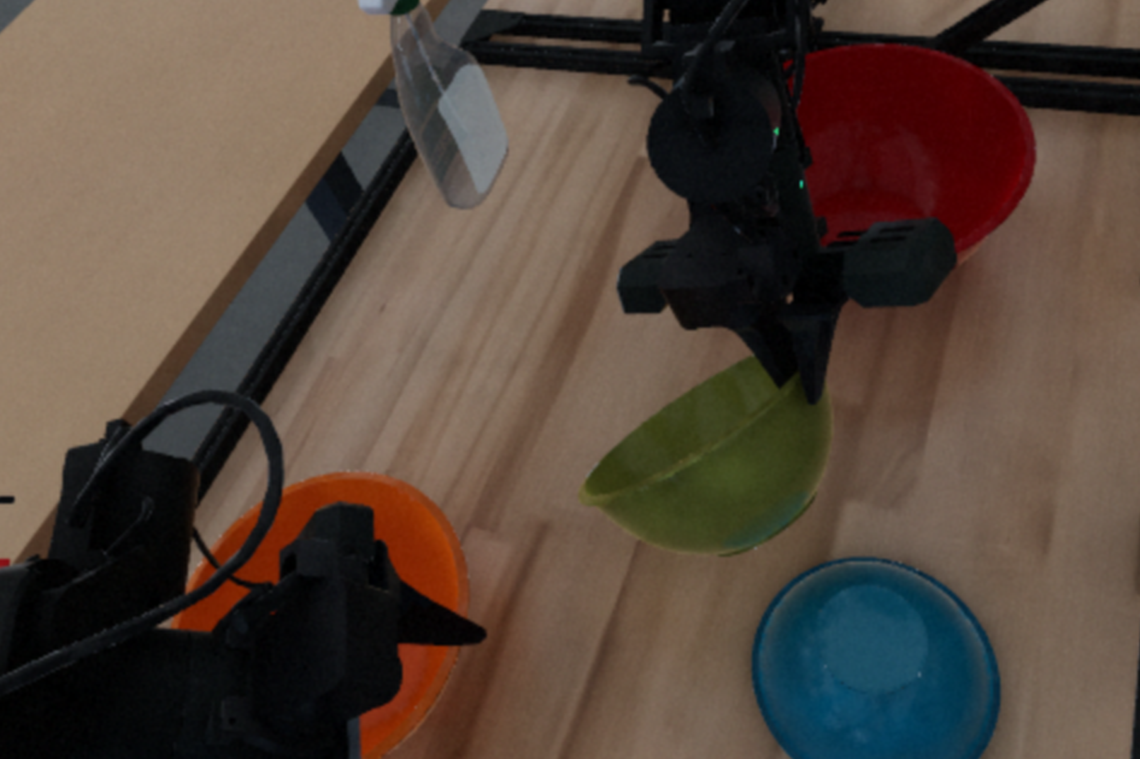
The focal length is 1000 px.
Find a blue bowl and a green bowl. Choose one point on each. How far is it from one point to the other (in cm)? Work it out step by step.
Blue bowl: at (842, 675), depth ≈ 60.7 cm
Green bowl: at (721, 497), depth ≈ 57.4 cm
Offset in the image plane ≈ 14.0 cm
Depth offset = 60.7 - 57.4 = 3.3 cm
Distance = √(offset in the image plane² + depth offset²) = √(14.0² + 3.3²) = 14.4 cm
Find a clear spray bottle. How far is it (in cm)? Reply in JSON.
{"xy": [461, 99], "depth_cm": 95.4}
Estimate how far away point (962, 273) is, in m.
0.840
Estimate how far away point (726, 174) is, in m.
0.452
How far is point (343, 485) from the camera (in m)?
0.753
